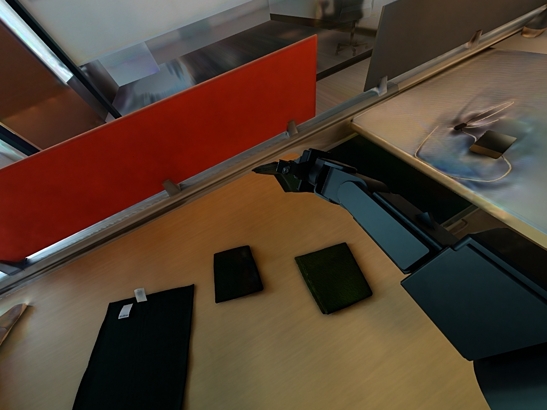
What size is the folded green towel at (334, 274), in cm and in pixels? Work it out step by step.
Physical size ≈ 15.8 cm
Opposite edges: (308, 288), (357, 264)
Apparent size = √((357 - 308)² + (288 - 264)²) = 55 px
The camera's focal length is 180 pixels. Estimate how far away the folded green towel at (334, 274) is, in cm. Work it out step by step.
Depth = focal length · physical size / apparent size = 180 · 15.8 / 55 = 51.7 cm
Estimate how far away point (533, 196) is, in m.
0.526
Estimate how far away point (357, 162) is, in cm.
87.9
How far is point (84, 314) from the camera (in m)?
0.606
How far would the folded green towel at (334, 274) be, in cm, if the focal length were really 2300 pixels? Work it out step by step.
Depth = focal length · physical size / apparent size = 2300 · 15.8 / 55 = 660.7 cm
